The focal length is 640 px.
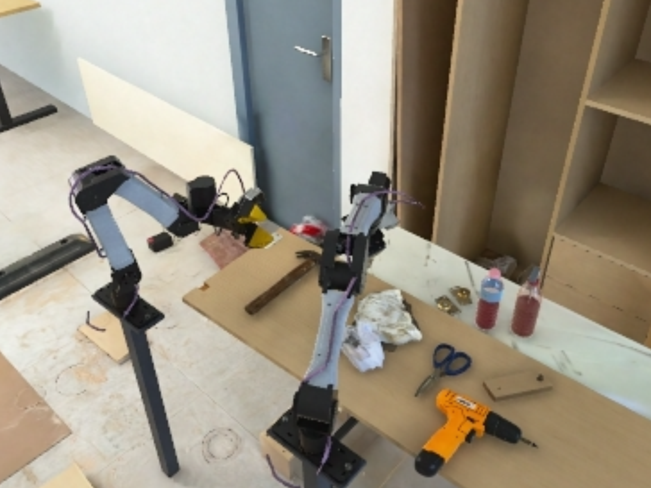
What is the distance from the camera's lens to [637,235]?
210.3cm

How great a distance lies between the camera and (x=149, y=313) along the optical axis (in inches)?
65.74

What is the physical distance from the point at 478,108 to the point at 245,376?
132.4 centimetres

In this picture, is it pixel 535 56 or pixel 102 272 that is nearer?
pixel 535 56

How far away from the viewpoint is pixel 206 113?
312.9 centimetres

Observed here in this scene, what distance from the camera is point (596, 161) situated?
2.19 metres

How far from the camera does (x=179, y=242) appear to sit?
3131 millimetres

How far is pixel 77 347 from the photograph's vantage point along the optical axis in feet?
8.58

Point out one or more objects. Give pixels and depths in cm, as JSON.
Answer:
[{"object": "white rag", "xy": [383, 315], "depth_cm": 164.2}]

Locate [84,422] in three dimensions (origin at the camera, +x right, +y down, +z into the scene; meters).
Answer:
(-0.856, 0.633, 2.340)

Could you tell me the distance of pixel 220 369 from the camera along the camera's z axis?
2.52 m

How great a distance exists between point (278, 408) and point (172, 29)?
1.82m

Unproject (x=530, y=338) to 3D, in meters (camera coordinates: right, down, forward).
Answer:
(0.517, 0.237, 1.619)

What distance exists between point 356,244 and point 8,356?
74.24 inches

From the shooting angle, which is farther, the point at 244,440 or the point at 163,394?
the point at 163,394

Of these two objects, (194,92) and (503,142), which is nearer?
(503,142)

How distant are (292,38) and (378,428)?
164.0 cm

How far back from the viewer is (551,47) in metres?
2.21
